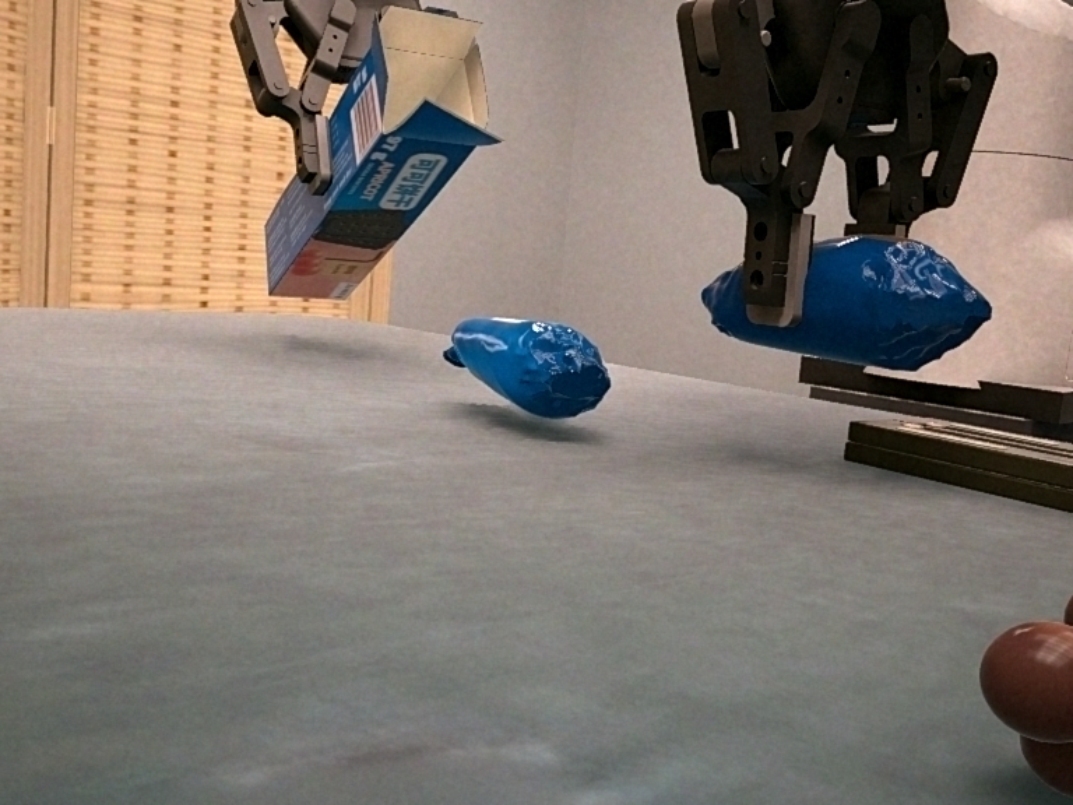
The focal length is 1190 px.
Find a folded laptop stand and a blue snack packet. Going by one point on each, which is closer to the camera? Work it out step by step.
Folded laptop stand: at (906, 452), depth ≈ 44.1 cm
Blue snack packet: at (854, 312), depth ≈ 37.7 cm
Comparison: 37.7 < 44.1
Closer to the camera: blue snack packet
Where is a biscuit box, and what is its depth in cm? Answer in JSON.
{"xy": [417, 140], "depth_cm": 56.4}
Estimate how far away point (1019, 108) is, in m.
0.699
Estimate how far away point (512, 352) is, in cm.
45.0
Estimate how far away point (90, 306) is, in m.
1.539
